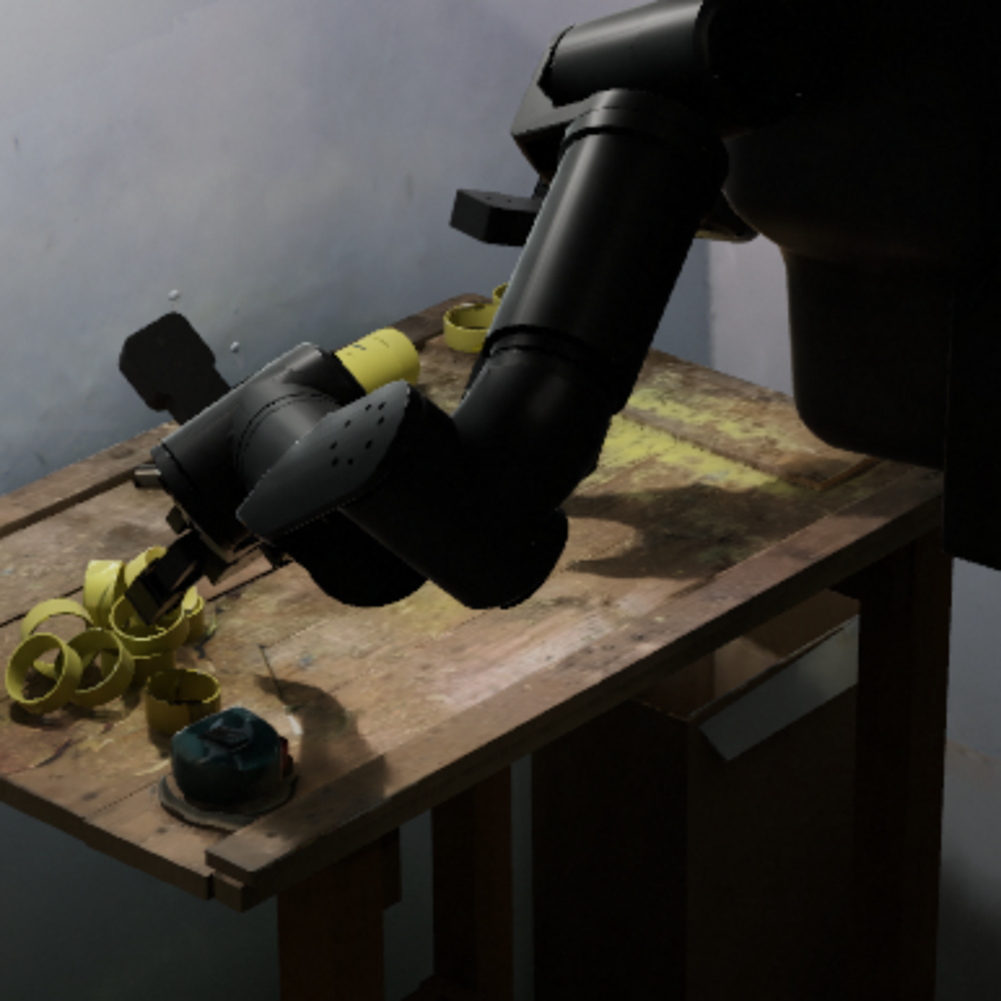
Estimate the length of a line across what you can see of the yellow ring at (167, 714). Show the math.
Physical size ~ 5.0 cm
Opposite edges: (145, 701), (220, 701)
Size in the image = 220 - 145 = 75 px
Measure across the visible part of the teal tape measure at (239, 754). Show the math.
Physical size ~ 7.5 cm
Opposite edges: (176, 782), (282, 736)
Size in the image = sqrt((282 - 176)**2 + (782 - 736)**2) = 116 px
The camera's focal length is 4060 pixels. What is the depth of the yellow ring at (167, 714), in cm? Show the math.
Depth = focal length * physical size / size in the image = 4060 * 5.0 / 75 = 270.7 cm
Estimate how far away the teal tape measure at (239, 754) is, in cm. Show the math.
Depth = focal length * physical size / size in the image = 4060 * 7.5 / 116 = 262.5 cm
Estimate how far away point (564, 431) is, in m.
2.15
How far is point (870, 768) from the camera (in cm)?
311.2
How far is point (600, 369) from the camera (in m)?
2.18
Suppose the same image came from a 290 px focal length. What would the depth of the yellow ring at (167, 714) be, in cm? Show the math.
Depth = focal length * physical size / size in the image = 290 * 5.0 / 75 = 19.3 cm
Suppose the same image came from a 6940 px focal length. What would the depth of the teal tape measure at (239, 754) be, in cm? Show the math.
Depth = focal length * physical size / size in the image = 6940 * 7.5 / 116 = 448.7 cm
